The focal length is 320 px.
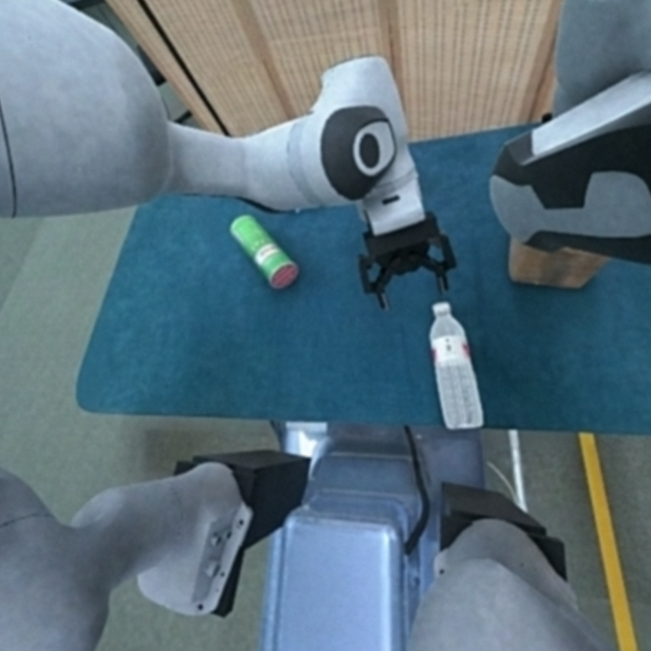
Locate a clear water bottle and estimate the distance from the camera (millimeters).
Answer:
(463, 394), 526 millimeters

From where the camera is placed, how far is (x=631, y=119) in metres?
0.10

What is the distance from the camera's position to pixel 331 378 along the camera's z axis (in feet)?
2.19

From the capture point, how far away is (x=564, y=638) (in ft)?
0.61

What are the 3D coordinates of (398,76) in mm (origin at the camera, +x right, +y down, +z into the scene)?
(274, -932, 1100)

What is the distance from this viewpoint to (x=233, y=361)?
74.5 centimetres

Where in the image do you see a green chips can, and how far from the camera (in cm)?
(256, 245), 73.6 cm

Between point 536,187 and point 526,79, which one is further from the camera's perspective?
point 526,79

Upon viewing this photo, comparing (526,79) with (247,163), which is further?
(526,79)

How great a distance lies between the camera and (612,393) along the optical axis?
517 millimetres

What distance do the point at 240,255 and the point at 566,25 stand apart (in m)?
0.74

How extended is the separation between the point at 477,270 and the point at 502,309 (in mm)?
95

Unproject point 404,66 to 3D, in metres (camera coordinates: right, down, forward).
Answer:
(0.284, -0.934, 1.055)

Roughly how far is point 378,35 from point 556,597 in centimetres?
141.4

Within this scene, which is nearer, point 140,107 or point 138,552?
point 140,107

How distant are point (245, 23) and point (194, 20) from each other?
0.638 feet

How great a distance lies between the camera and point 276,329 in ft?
2.42

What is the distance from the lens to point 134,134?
17.0 cm

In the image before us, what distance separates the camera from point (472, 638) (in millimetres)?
192
